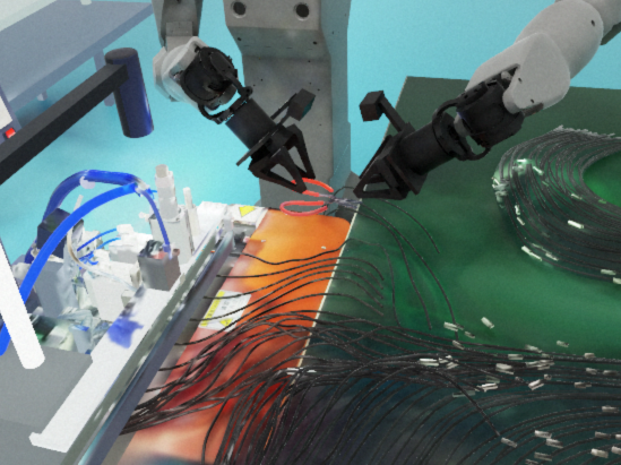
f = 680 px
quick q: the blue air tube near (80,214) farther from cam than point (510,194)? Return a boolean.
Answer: false
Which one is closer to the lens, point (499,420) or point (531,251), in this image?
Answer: point (499,420)
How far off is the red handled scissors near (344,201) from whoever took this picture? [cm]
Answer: 101 cm
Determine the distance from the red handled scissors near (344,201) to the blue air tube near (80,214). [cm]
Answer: 38 cm
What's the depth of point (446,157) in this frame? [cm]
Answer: 89 cm
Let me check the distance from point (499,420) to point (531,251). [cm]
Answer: 33 cm
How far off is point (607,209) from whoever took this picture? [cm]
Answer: 108 cm
